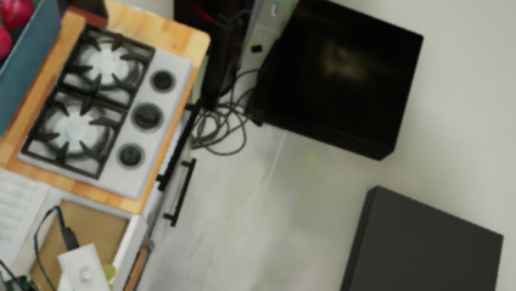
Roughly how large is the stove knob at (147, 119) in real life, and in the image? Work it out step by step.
True size ≈ 4.2 cm
Endpoints: (147, 105), (147, 129)
Apparent size = 129 - 105 = 24 px
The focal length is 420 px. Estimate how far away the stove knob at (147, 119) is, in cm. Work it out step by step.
Distance = focal length × true size / apparent size = 420 × 4.2 / 24 = 73.5 cm
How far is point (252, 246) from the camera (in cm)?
132.5
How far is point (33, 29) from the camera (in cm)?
65.5
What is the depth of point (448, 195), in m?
1.466
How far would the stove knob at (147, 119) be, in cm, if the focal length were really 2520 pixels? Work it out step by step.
Distance = focal length × true size / apparent size = 2520 × 4.2 / 24 = 441.0 cm
